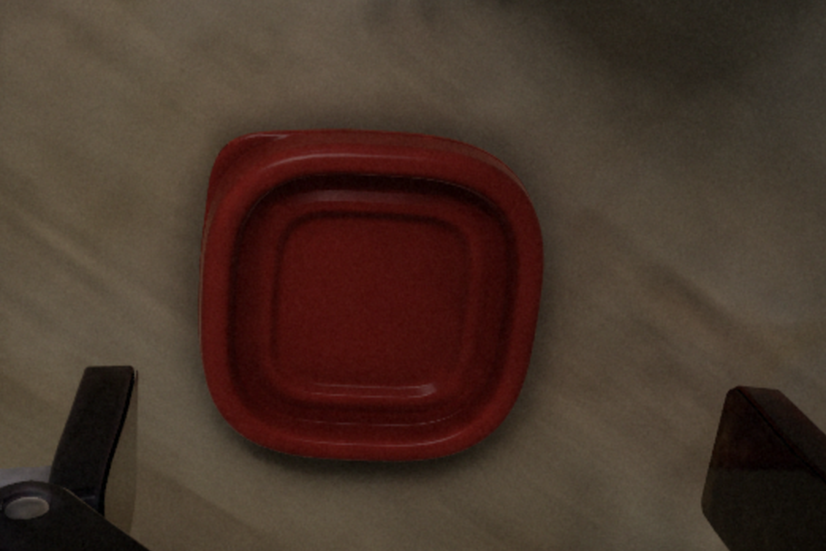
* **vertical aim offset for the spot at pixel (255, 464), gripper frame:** down 4.2 cm
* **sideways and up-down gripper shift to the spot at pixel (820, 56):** right 8.3 cm, up 4.5 cm
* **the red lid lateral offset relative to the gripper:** left 1.1 cm
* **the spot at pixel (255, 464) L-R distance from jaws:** left 2.5 cm
